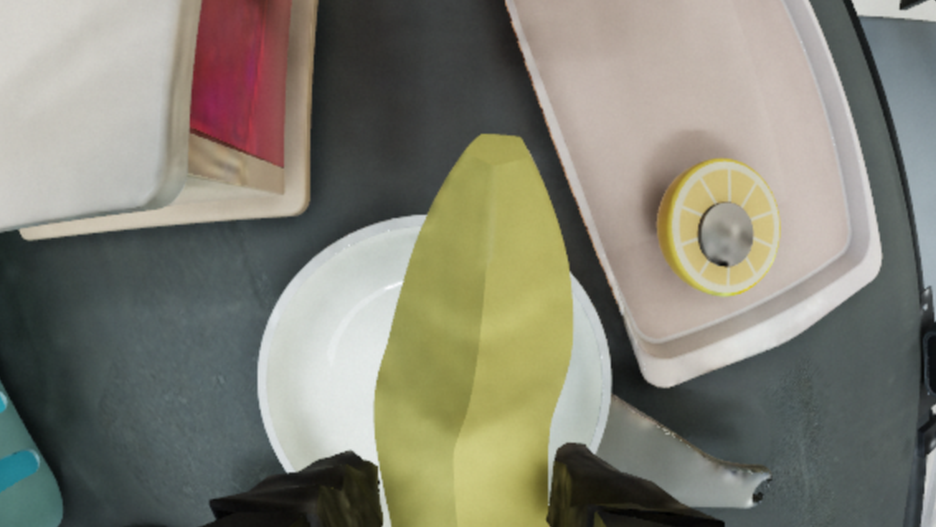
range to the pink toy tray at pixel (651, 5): 18.3 centimetres.
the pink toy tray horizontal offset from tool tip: Right by 6.7 centimetres.
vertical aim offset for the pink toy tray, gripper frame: Up by 13.9 centimetres.
